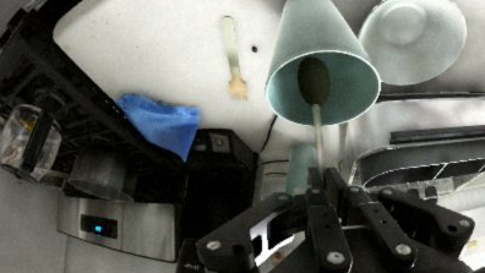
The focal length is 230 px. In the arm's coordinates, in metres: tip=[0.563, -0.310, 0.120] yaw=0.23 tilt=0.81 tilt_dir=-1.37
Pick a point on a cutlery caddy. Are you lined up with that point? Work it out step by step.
Cutlery caddy: at (404, 163)
Spot straight below the gripper: (306, 42)
Gap right in the image: about 0.114 m
Gap up in the image: about -0.062 m
Image right, in the arm's axes = (cos(yaw), sin(yaw)) = (cos(0.23), sin(0.23)) = (0.974, 0.228)
Image up, in the arm's axes = (-sin(yaw), cos(yaw)) = (-0.228, 0.974)
Move = gap right * image right + gap up * image up = 0.114 * (0.974, 0.228) + (-0.062) * (-0.228, 0.974) = (0.125, -0.034) m
New position = tip + move = (0.563, -0.310) + (0.125, -0.034) = (0.688, -0.344) m
Distance to move = sqrt(0.125^2 + (-0.034)^2) = 0.130 m
Lined up (within 0.02 m)? 0.130 >= 0.02, so no
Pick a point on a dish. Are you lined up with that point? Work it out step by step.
Dish: at (419, 21)
Spot straight below the gripper: (306, 42)
Gap right in the image: about 0.142 m
Gap up in the image: about 0.037 m
Image right, in the arm's axes = (cos(yaw), sin(yaw)) = (cos(0.23), sin(0.23)) = (0.974, 0.228)
Image up, in the arm's axes = (-sin(yaw), cos(yaw)) = (-0.228, 0.974)
Move = gap right * image right + gap up * image up = 0.142 * (0.974, 0.228) + 0.037 * (-0.228, 0.974) = (0.130, 0.068) m
New position = tip + move = (0.563, -0.310) + (0.130, 0.068) = (0.693, -0.242) m
Distance to move = sqrt(0.130^2 + 0.068^2) = 0.147 m
Lined up (within 0.02 m)? 0.147 >= 0.02, so no
